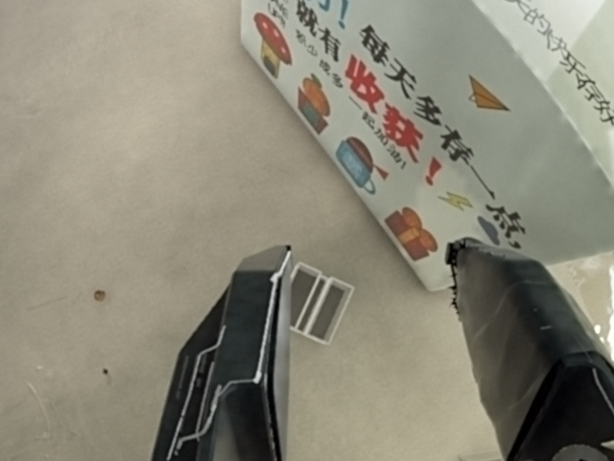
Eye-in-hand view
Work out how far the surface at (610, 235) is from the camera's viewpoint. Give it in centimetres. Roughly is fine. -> 10 centimetres.
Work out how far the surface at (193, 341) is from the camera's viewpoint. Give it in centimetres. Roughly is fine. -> Approximately 7 centimetres.
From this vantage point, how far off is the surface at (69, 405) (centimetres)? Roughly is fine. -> It's roughly 19 centimetres from the lens.
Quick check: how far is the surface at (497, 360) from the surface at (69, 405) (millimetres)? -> That's roughly 201 millimetres.
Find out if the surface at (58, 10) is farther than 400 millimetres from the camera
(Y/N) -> N
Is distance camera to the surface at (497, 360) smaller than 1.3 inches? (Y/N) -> N
